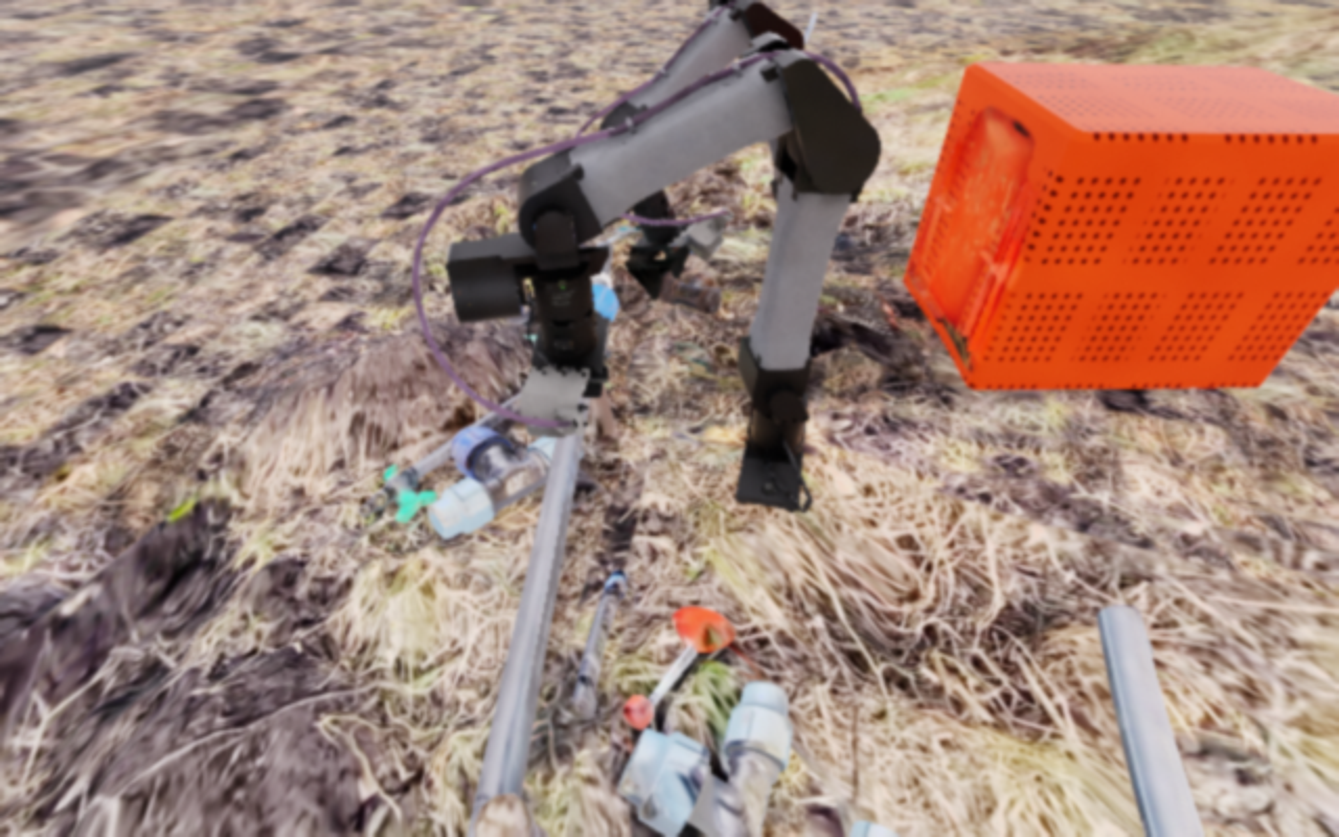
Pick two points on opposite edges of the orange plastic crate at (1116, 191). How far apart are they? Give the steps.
Physical span ≈ 44.8 cm
Edge pixels: (1121, 65), (1121, 388)
Span in the image = 388 - 65 = 323 px
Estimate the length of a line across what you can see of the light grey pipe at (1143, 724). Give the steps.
Physical span ≈ 4.0 cm
Edge pixels: (1119, 731), (1169, 717)
Span in the image = √((1169 - 1119)² + (731 - 717)²) = 52 px
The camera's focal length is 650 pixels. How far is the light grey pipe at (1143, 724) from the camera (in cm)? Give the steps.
Depth = focal length × physical span / span in the image = 650 × 4.0 / 52 = 50.0 cm
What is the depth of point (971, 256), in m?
0.93
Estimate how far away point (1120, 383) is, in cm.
93.1
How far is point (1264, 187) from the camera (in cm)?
74.5
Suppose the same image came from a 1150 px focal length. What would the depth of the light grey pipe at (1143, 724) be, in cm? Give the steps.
Depth = focal length × physical span / span in the image = 1150 × 4.0 / 52 = 88.5 cm
